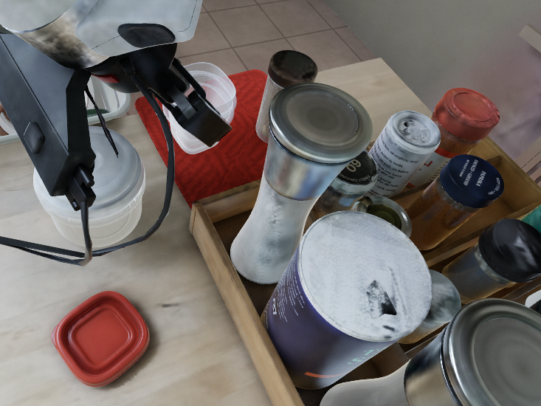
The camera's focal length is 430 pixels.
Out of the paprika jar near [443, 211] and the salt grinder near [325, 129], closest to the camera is the salt grinder.
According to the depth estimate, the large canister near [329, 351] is 11.1 inches from the camera.
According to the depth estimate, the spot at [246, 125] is 20.5 inches from the camera.
